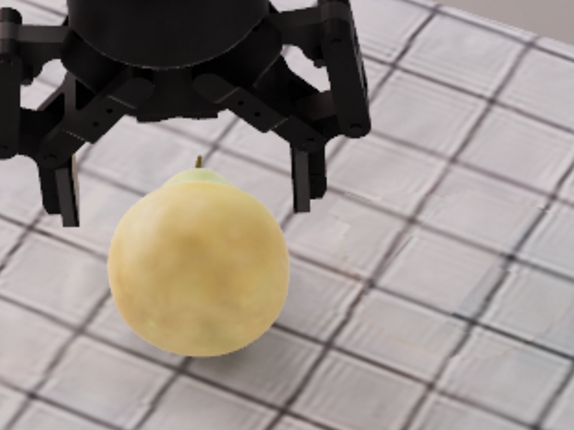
Q1. Work out how far point (552, 405) is from the camera's viewpoint. Answer in cm.
A1. 142 cm

Q2. Depth reading at the yellow fruit located at (179, 253)? Answer in cm.
A2. 139 cm

Q3. From the camera's point of view, is point (43, 91) more than 80 cm away?
A3. Yes

Q4. If I'm looking through this camera, how far away is point (255, 259)? Answer in cm.
A4. 140 cm

